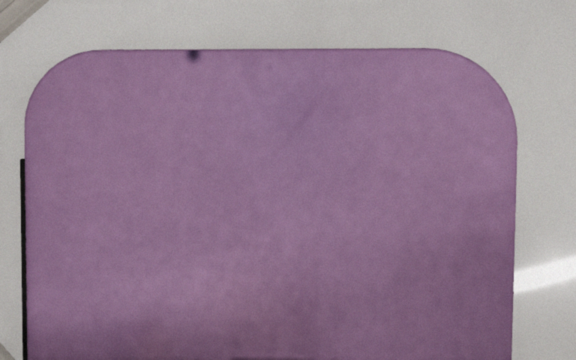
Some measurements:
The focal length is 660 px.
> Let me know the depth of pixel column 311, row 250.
Somewhere near 6.6 cm.
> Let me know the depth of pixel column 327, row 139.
Somewhere near 6.5 cm.
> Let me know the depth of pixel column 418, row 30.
Somewhere near 15.3 cm.
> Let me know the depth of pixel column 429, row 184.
Somewhere near 6.5 cm.
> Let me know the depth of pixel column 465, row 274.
Somewhere near 6.6 cm.
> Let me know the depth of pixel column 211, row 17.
Somewhere near 15.2 cm.
